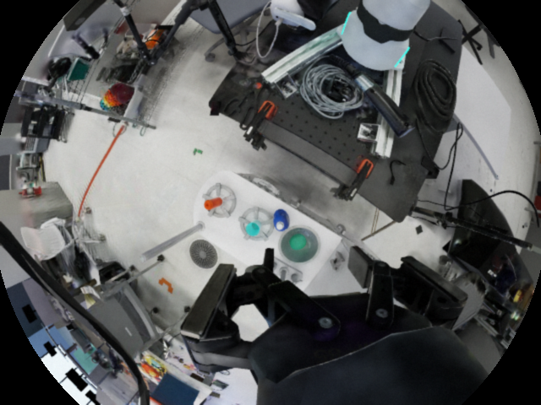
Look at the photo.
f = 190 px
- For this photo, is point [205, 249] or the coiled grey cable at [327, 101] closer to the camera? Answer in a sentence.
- The coiled grey cable at [327, 101] is the nearer one.
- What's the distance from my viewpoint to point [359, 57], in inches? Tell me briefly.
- Roughly 12.2 inches from the viewpoint.
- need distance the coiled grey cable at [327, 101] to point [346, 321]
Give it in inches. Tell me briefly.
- About 16.6 inches apart.
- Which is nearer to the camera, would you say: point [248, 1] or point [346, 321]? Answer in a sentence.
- Point [346, 321] sits closer.
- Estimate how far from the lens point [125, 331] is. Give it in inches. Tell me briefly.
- Looks like 29.3 inches.
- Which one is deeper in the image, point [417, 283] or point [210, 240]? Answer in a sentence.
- Point [210, 240] is deeper.
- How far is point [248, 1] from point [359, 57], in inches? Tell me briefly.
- approx 30.5 inches
